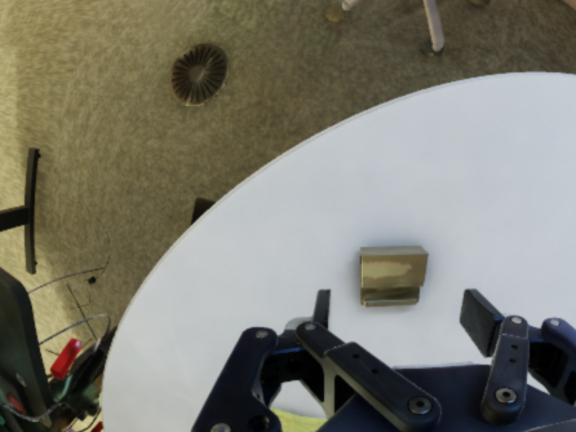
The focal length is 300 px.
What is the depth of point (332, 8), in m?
0.696
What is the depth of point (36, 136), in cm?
85.4
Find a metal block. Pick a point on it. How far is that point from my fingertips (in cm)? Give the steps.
Where the fingertips would meet: pixel (396, 298), depth ~ 16.6 cm
Metal block: pixel (404, 278), depth ~ 19.5 cm
Forward = object depth - fingertip depth = 19.5 - 16.6 = 2.9 cm
Right of the fingertips ~ 1.2 cm
Down from the fingertips ~ -0.8 cm
Total distance = sqrt(forward**2 + right**2 + down**2) = sqrt(2.9**2 + 1.2**2 + (-0.8)**2) = 3.2 cm
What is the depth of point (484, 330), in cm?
12.6
